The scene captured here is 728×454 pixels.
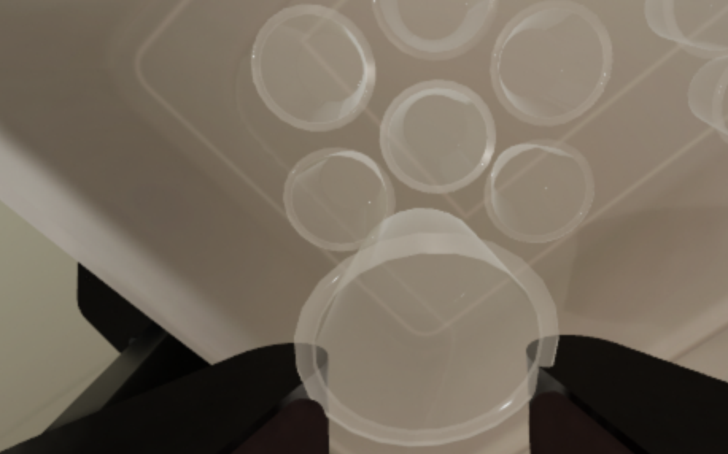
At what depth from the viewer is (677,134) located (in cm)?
14.9

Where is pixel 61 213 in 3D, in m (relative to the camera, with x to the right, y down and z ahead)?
(-0.094, -0.008, 0.141)

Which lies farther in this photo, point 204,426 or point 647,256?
point 647,256

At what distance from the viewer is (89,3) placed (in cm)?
14.4

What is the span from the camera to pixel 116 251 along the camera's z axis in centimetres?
14.7

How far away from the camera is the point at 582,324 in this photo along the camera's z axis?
0.159m

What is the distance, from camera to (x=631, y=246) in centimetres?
15.7

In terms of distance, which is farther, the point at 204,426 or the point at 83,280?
the point at 83,280

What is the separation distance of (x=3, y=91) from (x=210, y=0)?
0.075 meters

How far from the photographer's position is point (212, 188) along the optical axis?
0.186 meters

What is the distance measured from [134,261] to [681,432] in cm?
15.7

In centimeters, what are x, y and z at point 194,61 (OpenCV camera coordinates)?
(-7.2, -7.6, 17.0)

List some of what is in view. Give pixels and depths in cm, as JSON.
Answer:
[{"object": "clear cup", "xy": [366, 335], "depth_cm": 8.9}]

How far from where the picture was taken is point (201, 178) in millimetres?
184

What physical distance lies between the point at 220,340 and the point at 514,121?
0.149m

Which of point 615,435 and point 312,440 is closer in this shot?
point 615,435

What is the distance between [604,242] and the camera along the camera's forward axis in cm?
16.9

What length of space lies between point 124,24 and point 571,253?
0.747ft
